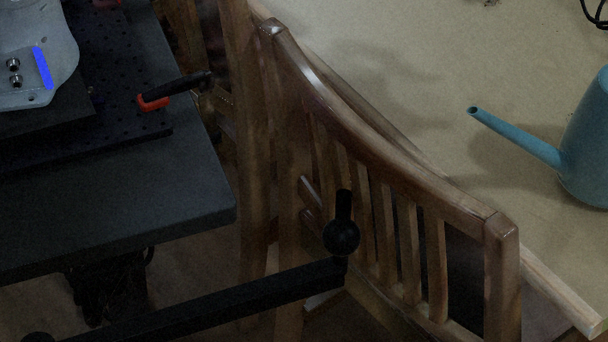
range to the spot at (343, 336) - 9.6 feet.
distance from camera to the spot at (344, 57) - 7.7 feet.
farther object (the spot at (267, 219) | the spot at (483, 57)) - The spot at (267, 219).
